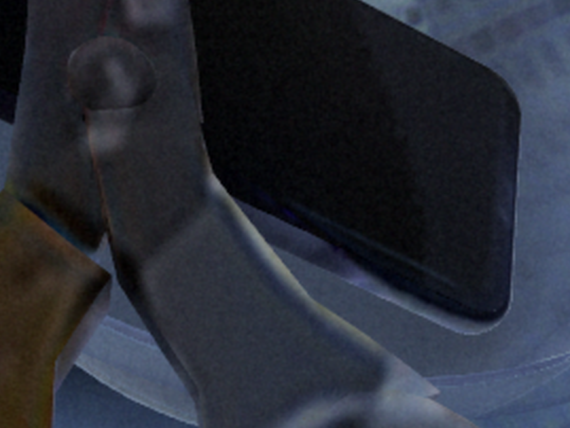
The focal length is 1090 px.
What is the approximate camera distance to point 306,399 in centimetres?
11.5

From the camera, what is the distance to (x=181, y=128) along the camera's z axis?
0.134 m

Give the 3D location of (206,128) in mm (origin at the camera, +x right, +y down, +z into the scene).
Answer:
(-18, -19, 246)

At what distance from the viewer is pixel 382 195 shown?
0.863 feet

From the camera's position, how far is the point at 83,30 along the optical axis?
0.148 metres

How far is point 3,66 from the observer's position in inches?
8.85

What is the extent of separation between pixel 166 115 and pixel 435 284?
0.134 m

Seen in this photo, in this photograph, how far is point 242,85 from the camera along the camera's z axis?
0.846ft

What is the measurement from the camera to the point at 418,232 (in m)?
0.263

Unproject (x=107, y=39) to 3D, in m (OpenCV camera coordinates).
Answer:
(-0.022, -0.022, 0.137)

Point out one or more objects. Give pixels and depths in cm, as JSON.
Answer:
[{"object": "scissors", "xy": [193, 289], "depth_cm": 12.1}]

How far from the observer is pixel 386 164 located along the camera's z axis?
269 mm
